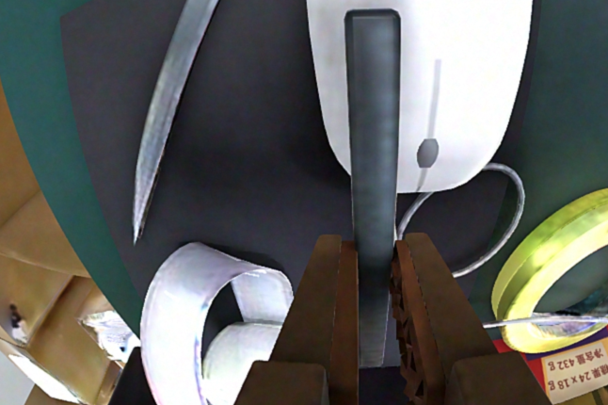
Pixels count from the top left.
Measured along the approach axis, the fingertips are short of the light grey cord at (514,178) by 5.4 cm.
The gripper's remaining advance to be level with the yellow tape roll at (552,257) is 4.7 cm.
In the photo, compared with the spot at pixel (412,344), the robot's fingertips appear higher.
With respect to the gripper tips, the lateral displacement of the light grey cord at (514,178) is 5.7 cm to the right.
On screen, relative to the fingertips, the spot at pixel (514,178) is higher.
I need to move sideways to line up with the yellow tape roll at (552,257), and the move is 7.9 cm to the right.
